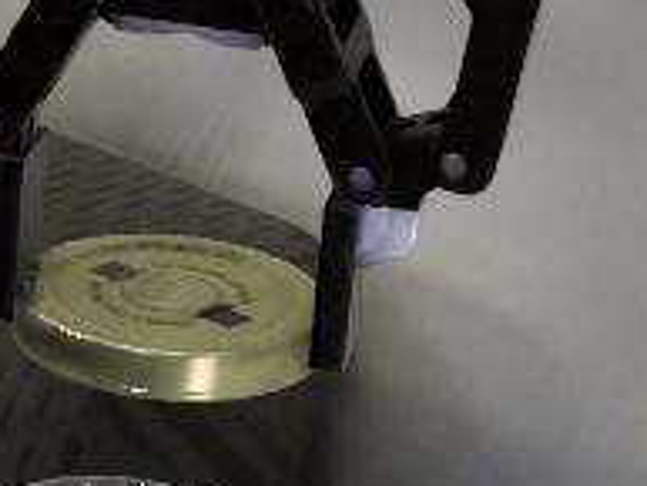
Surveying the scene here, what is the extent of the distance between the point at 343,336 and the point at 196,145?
591 millimetres

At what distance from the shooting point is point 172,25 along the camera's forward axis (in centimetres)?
68.0

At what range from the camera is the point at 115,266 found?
722 millimetres

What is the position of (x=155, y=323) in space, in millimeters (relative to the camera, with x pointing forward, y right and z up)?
(695, -34, -16)

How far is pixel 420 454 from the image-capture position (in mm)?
1247

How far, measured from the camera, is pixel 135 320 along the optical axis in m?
0.696

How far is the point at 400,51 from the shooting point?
1210 mm

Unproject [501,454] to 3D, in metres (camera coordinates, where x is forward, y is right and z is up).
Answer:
(1.223, 0.064, -0.076)

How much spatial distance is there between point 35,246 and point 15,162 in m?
0.029

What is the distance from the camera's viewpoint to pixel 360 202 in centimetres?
68.3

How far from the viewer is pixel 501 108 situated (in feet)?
2.202

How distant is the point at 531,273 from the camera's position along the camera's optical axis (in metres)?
1.196
